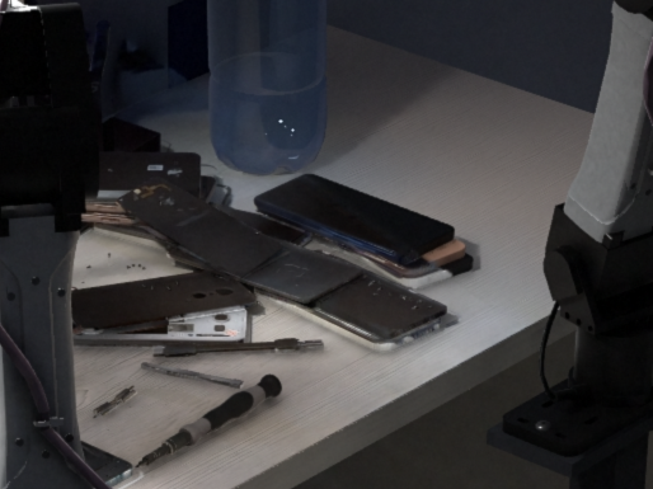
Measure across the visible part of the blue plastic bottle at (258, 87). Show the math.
Physical span ≈ 10.1 cm
Edge pixels: (208, 87), (326, 87)
Apparent span = 326 − 208 = 118 px
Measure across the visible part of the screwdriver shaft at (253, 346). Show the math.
Physical span ≈ 13.5 cm
Edge pixels: (152, 351), (323, 343)
Apparent span = √((323 − 152)² + (351 − 343)²) = 171 px
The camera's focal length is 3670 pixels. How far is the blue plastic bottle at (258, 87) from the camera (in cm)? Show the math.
Depth = focal length × physical span / apparent span = 3670 × 10.1 / 118 = 314.1 cm
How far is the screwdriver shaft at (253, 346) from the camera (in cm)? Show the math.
Depth = focal length × physical span / apparent span = 3670 × 13.5 / 171 = 289.7 cm
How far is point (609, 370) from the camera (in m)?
2.77
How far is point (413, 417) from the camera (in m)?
2.84
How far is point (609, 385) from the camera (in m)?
2.77
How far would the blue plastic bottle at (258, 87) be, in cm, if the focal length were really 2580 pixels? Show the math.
Depth = focal length × physical span / apparent span = 2580 × 10.1 / 118 = 220.8 cm
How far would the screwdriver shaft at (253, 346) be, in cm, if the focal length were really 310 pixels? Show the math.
Depth = focal length × physical span / apparent span = 310 × 13.5 / 171 = 24.5 cm
